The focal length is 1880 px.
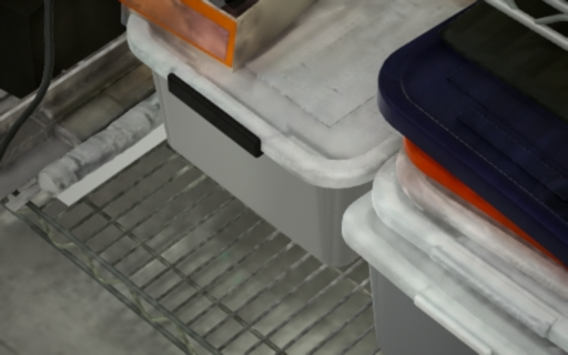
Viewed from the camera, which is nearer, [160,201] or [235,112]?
[235,112]

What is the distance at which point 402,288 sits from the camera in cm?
150.1

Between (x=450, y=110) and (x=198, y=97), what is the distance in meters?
0.231

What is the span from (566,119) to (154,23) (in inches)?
15.48

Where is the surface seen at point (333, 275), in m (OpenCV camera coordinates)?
(0.050, 0.099, 1.901)

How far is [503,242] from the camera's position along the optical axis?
58.51 inches

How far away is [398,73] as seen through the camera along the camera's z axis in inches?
61.17

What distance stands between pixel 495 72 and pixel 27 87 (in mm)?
519

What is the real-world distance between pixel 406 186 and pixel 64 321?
0.476m

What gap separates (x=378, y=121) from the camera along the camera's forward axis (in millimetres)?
1612

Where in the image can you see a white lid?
(519,288)

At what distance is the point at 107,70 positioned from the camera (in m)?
1.848

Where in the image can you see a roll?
(139,137)

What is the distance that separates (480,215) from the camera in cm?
151.4

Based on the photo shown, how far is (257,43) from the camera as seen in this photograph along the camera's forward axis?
166.3 centimetres

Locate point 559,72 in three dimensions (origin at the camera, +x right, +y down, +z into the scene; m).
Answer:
(0.228, -0.087, 1.555)

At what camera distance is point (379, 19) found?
1.699 meters

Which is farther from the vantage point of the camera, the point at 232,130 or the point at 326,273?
the point at 326,273

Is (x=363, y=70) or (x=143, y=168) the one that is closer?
(x=363, y=70)
